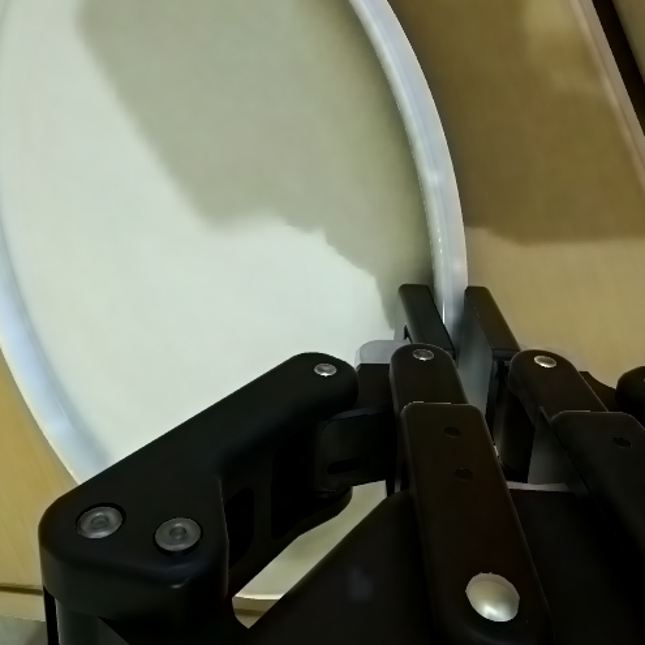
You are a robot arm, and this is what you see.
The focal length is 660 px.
(1) How big is the depth gap between the spot at (13, 589) and the spot at (465, 100)?
A) 129 mm
B) 62 mm
C) 266 mm
D) 30 mm
Solution: C)
(2) Please tell me the depth of the spot at (302, 605) as seen from the camera.
A) 78 mm
B) 163 mm
Solution: A)
(3) Please tell me the depth of the spot at (125, 160) as seen from the camera.
A) 124 mm
B) 237 mm
Solution: B)
(4) What is the depth value of the spot at (368, 11)?
A) 138 mm
B) 76 mm
Solution: A)
(5) Give the depth of the spot at (490, 89) relative to the camera.
A) 324 mm
B) 176 mm
C) 52 mm
D) 96 mm
Solution: B)
(6) Checking: how far is the spot at (516, 164) from my camera right now?
A) 48 mm
B) 25 mm
C) 181 mm
D) 94 mm
Solution: C)
